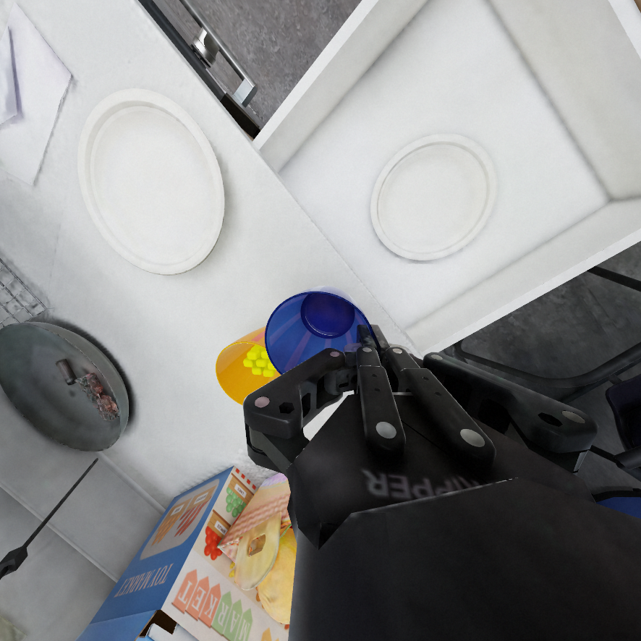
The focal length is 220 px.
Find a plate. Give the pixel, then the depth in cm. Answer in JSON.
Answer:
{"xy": [139, 136], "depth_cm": 20.9}

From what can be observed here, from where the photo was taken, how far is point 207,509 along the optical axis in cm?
35.5

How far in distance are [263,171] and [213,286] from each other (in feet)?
0.501

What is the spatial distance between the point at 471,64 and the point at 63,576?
981mm

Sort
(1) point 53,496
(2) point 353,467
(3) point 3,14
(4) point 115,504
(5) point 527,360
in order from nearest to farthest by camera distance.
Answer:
(2) point 353,467 < (3) point 3,14 < (1) point 53,496 < (4) point 115,504 < (5) point 527,360

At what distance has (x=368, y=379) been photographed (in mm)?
95

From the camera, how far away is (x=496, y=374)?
1.208 m

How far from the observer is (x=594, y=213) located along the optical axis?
0.321m

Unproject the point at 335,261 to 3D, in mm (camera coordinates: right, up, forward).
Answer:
(14, 71, 246)

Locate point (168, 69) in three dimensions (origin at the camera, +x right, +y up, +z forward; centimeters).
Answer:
(-15.5, 25.8, 19.3)

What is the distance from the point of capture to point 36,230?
0.286m

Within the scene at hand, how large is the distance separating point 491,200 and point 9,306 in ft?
2.610

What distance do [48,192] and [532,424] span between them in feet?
1.696

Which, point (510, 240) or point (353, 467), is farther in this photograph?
point (510, 240)

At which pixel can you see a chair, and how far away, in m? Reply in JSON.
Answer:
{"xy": [635, 395], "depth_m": 0.658}

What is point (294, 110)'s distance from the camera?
25.0cm

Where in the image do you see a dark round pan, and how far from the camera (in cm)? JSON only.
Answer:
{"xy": [70, 406], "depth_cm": 41.3}

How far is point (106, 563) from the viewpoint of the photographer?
41.0 cm

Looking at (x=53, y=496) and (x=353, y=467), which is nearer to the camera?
(x=353, y=467)

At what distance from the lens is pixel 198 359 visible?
33.1cm

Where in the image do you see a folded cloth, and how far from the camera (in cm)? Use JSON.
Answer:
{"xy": [34, 78], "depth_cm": 20.9}

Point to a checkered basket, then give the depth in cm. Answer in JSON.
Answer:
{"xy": [234, 544], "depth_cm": 34.0}
